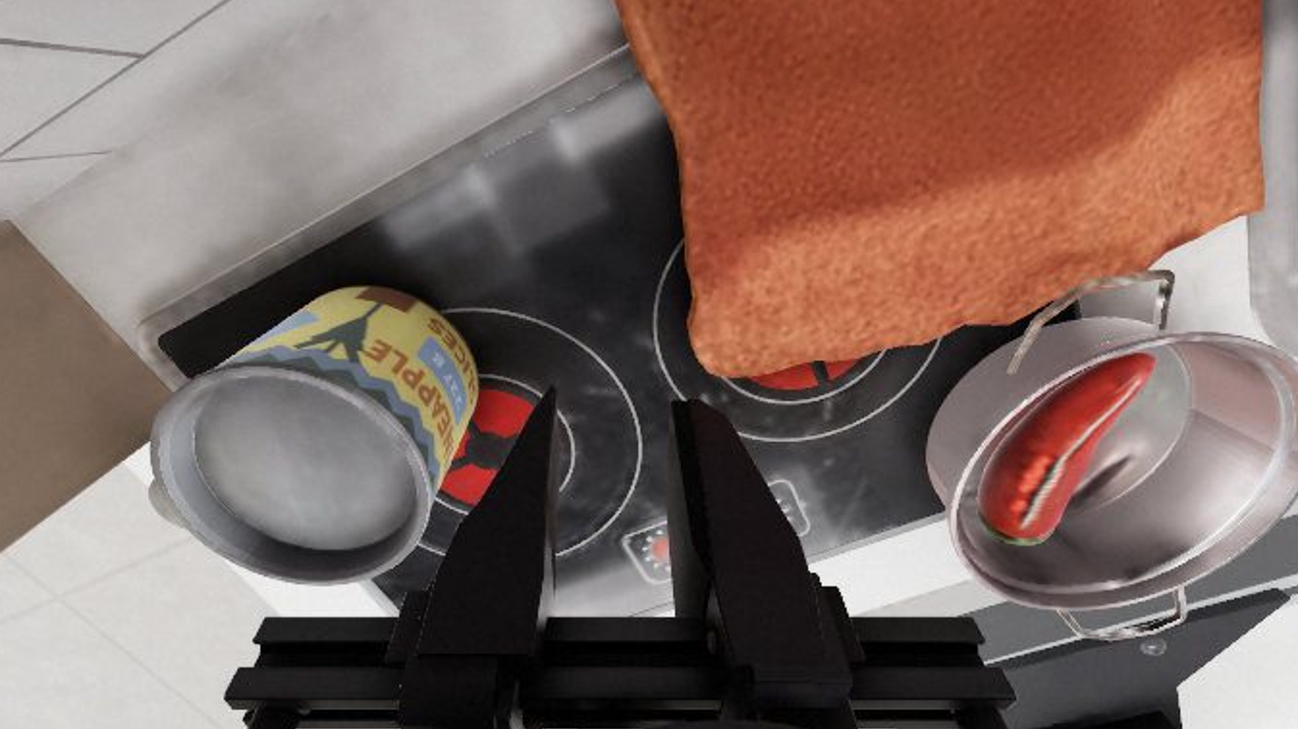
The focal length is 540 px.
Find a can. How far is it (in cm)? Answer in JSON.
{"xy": [359, 486], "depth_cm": 13.6}
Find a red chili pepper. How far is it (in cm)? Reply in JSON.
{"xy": [1057, 458], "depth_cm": 14.7}
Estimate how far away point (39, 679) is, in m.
1.07
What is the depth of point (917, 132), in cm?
13.5
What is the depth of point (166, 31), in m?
0.11
